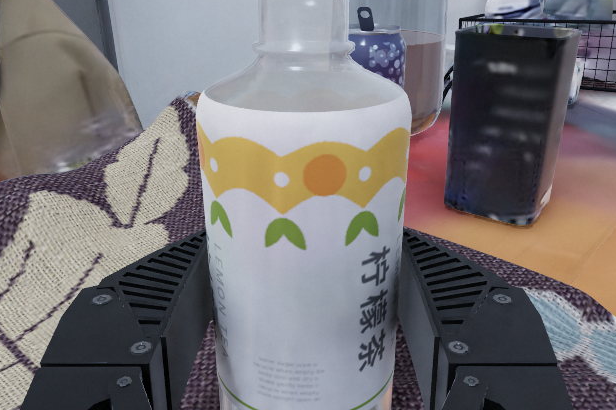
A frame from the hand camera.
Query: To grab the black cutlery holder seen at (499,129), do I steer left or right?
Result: right
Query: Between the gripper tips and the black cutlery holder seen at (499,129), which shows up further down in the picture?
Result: the gripper tips
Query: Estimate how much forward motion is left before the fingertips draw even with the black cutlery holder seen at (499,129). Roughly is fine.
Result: 0.16 m
